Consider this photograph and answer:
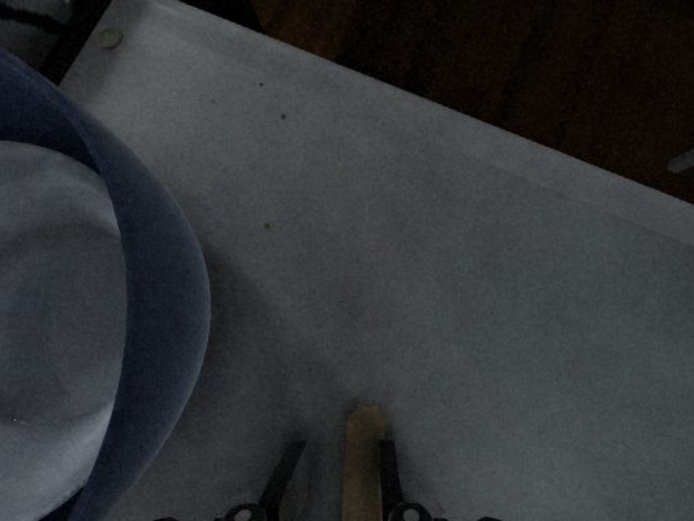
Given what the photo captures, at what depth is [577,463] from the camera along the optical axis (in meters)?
0.112

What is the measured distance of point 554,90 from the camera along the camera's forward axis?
1046 millimetres

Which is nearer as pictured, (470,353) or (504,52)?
(470,353)

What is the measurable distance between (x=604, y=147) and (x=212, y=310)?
57.56 inches

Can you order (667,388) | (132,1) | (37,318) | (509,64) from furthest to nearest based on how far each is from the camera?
1. (509,64)
2. (132,1)
3. (37,318)
4. (667,388)

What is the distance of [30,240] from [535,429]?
0.246 meters

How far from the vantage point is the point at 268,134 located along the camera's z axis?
145 mm

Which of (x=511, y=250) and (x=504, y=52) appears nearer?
(x=511, y=250)

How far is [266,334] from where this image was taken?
0.133 m

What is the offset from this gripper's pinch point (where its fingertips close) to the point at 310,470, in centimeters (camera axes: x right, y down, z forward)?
(-1.4, 0.6, 0.6)

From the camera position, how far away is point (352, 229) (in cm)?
13.5

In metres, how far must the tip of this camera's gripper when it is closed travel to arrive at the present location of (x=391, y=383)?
0.038

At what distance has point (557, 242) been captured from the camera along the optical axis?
0.123 m

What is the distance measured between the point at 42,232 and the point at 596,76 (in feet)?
5.393

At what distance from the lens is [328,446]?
0.124m

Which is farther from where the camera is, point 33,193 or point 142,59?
point 142,59

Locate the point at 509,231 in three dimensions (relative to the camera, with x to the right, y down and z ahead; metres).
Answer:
(0.080, -0.014, 0.127)

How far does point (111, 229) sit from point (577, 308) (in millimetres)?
215

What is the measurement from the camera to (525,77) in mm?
1064

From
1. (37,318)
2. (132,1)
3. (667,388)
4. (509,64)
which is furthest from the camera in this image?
(509,64)

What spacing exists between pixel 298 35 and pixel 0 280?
141.9 centimetres

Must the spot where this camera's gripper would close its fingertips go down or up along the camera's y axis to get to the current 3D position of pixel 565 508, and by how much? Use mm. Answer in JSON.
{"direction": "down", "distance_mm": 20}

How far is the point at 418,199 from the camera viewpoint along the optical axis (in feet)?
0.436

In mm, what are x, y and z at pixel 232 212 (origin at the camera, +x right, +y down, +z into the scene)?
(-55, -23, 142)

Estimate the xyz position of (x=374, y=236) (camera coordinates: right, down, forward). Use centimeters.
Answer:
(1.5, -1.2, 13.3)

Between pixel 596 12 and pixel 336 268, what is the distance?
69.27 inches

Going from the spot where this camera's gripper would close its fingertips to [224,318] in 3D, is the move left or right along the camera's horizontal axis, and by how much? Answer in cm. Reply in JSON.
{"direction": "left", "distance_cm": 5.6}
